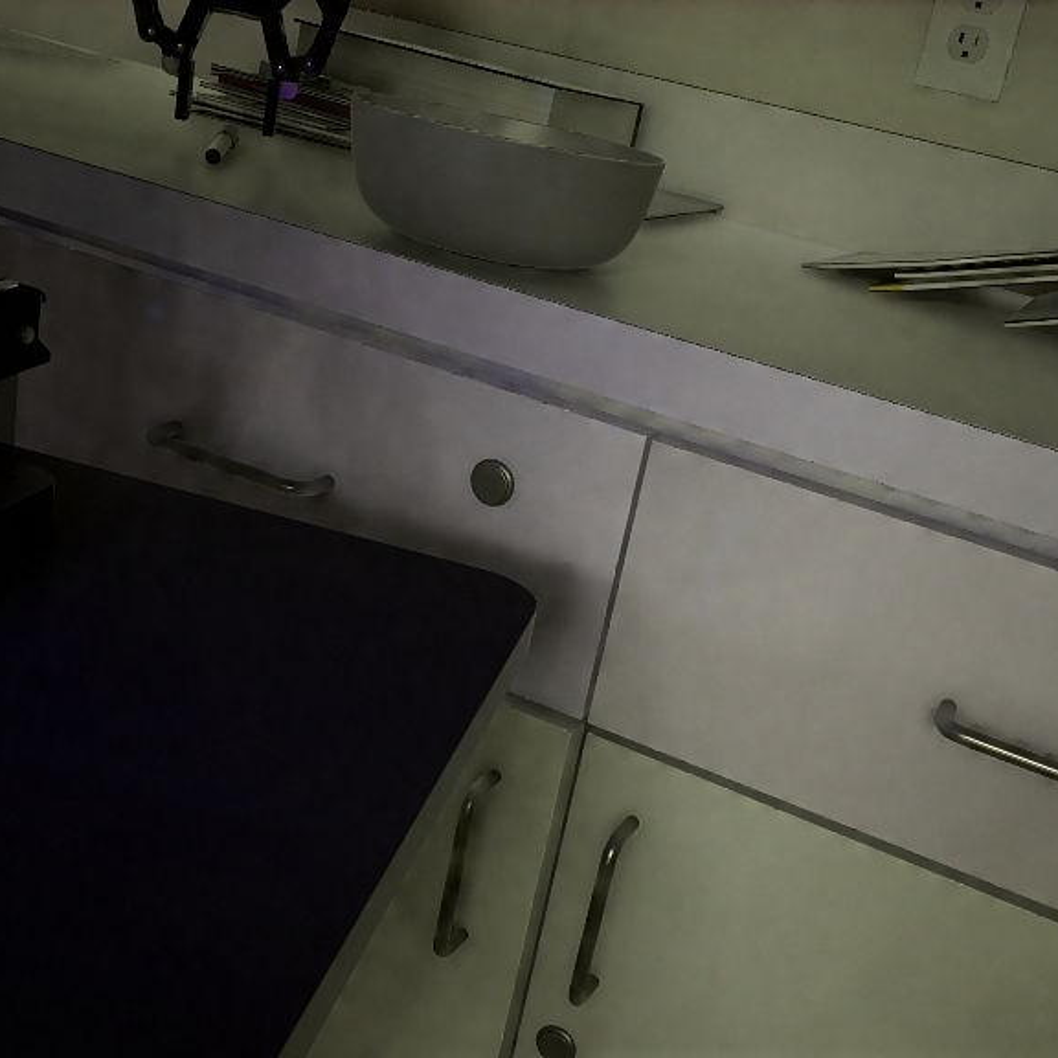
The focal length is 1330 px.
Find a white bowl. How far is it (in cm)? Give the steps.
Position in the image: (515, 180)
Opposite edges: (353, 160), (644, 218)
Span in pixels = √((644 − 353)² + (218 − 160)²) = 297 px
Physical span ≈ 15.2 cm
Depth = focal length × physical span ÷ span in pixels = 1330 × 15.2 ÷ 297 = 68.1 cm
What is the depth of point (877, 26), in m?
1.125
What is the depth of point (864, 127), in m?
1.129
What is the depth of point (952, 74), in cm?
110.6
